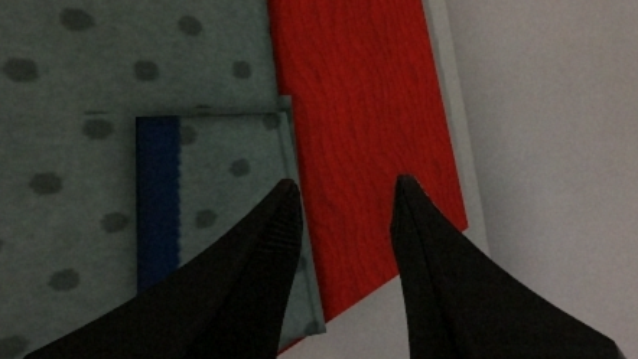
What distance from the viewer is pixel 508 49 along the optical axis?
0.253 m

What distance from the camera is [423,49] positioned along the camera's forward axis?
194mm

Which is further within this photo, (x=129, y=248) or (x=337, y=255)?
(x=337, y=255)

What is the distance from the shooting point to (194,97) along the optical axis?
14.6 cm

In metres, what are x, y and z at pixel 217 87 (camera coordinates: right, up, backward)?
(-0.042, 0.041, -0.148)

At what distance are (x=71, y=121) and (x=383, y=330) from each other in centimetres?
28.5

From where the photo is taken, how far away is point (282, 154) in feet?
0.524

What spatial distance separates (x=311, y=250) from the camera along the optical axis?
0.575 ft

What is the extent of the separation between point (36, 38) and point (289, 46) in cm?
9.1

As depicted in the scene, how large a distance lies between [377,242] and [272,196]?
0.407 ft

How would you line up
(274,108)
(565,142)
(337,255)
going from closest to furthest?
(274,108)
(337,255)
(565,142)

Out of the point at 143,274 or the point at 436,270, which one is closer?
the point at 436,270

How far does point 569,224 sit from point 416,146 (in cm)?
17.9

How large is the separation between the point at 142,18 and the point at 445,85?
0.848 ft

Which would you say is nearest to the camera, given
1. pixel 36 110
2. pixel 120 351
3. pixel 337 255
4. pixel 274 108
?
pixel 120 351

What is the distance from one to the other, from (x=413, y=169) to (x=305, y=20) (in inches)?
4.23

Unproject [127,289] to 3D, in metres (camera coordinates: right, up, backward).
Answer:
(-0.073, -0.042, -0.148)

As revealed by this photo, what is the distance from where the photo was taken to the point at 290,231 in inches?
3.81

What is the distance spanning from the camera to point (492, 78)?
0.277 metres

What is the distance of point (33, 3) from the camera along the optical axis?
0.123 m

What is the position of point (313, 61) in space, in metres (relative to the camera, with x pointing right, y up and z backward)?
(-0.001, 0.062, -0.168)

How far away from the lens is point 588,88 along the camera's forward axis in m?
0.209

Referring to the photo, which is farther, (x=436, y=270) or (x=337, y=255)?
(x=337, y=255)
